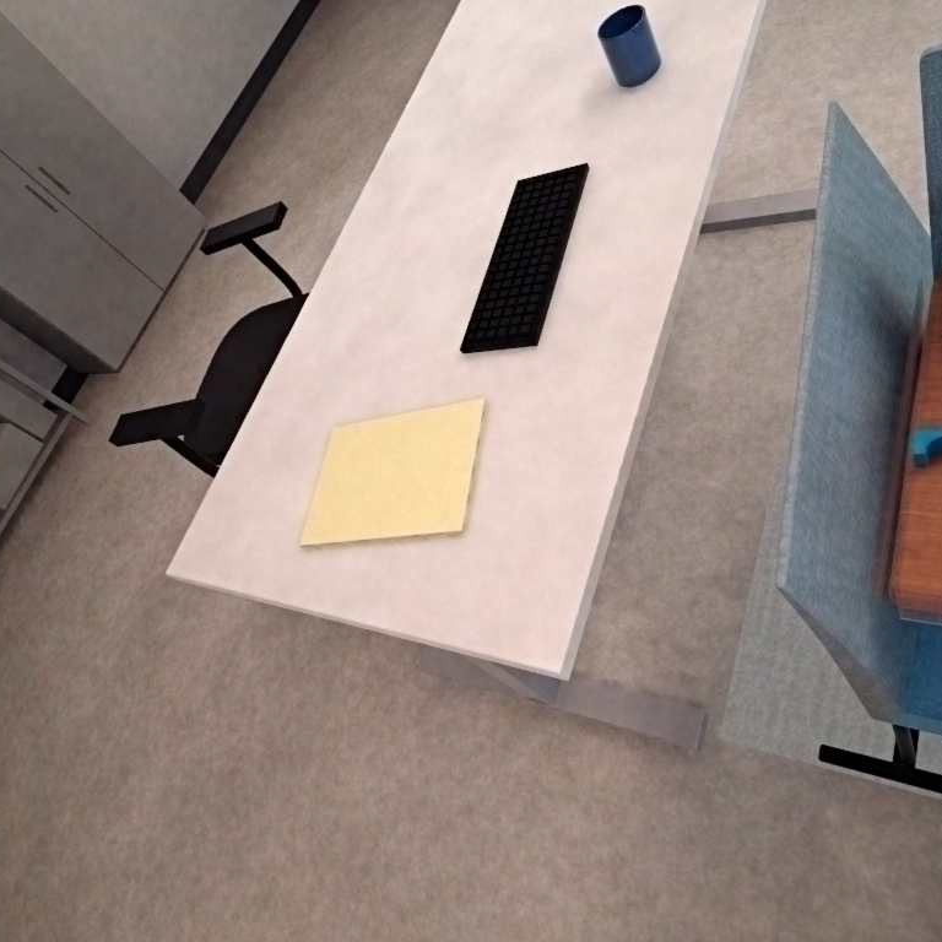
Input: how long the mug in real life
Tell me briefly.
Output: 121 mm, roughly.
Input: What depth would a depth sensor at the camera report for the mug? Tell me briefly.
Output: Estimated at 1241 mm.
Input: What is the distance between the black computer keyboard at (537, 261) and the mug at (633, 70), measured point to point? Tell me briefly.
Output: 395 mm or so.
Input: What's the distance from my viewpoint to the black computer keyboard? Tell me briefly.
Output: About 1142 mm from the camera.
